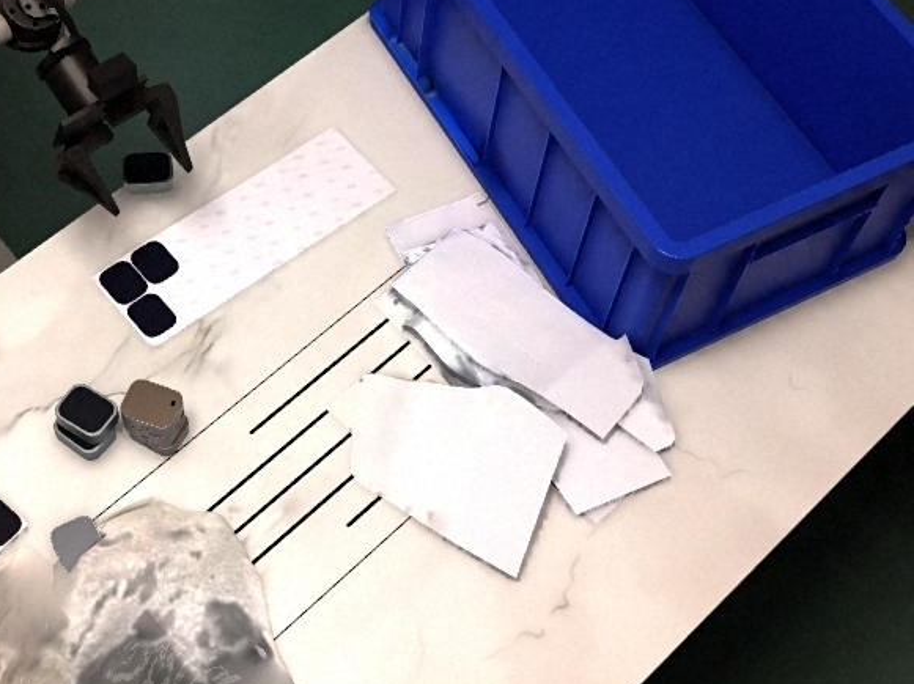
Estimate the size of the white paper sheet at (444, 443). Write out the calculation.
True size ≈ 24.2 cm
Edge pixels: (350, 387), (542, 502)
Size in pixels = √((542 - 350)² + (502 - 387)²) = 224 px
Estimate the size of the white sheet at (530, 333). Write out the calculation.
True size ≈ 28.3 cm
Edge pixels: (417, 259), (633, 402)
Size in pixels = √((633 - 417)² + (402 - 259)²) = 259 px
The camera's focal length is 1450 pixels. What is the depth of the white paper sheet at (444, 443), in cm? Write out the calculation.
Distance = focal length · true size / size in pixels = 1450 · 24.2 / 224 = 156.7 cm
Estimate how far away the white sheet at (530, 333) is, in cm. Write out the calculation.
Distance = focal length · true size / size in pixels = 1450 · 28.3 / 259 = 158.4 cm
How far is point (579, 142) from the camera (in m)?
1.429
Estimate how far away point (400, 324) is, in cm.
159.3
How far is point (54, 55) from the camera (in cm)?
142.8
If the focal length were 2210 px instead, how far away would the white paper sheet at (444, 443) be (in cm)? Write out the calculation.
Distance = focal length · true size / size in pixels = 2210 · 24.2 / 224 = 238.8 cm
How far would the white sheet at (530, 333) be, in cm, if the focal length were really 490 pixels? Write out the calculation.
Distance = focal length · true size / size in pixels = 490 · 28.3 / 259 = 53.5 cm
